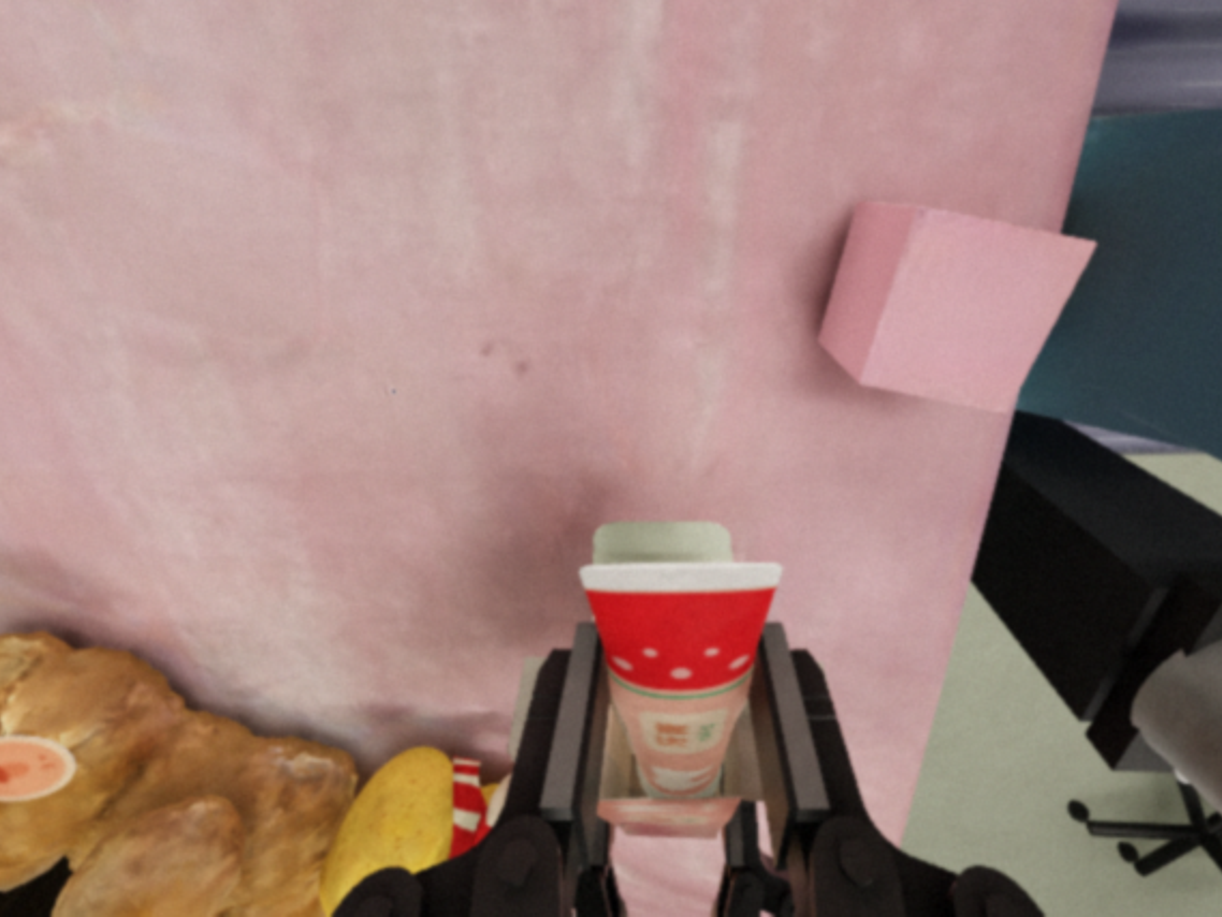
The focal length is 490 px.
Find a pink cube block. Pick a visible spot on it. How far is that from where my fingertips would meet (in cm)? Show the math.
Where the fingertips would meet: at (679, 670), depth ~ 11.1 cm
Pink cube block: at (898, 275), depth ~ 18.9 cm
Forward = object depth - fingertip depth = 18.9 - 11.1 = 7.8 cm
Right of the fingertips ~ 8.6 cm
Down from the fingertips ~ -10.9 cm
Total distance = sqrt(forward**2 + right**2 + down**2) = sqrt(7.8**2 + 8.6**2 + (-10.9)**2) = 15.9 cm
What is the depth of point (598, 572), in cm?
8.4
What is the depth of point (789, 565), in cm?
32.6
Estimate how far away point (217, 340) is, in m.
0.26
